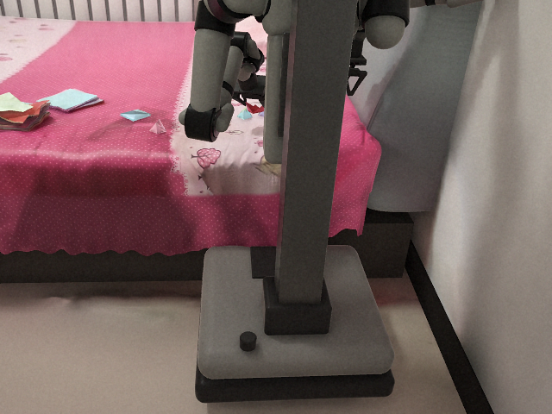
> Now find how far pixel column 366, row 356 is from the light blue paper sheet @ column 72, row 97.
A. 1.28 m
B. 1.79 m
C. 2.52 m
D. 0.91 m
A
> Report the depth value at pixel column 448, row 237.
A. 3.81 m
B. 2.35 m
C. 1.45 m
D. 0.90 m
C
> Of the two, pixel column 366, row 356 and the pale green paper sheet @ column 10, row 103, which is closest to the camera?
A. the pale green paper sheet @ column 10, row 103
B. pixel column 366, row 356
B
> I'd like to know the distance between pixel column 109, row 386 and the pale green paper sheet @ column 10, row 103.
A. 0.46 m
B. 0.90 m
B
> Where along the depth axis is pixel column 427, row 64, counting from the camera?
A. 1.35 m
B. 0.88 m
A
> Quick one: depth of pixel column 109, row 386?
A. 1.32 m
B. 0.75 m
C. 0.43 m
A
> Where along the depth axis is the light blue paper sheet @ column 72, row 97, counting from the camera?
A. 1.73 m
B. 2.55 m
A
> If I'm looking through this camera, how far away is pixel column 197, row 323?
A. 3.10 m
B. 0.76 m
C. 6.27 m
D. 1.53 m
D
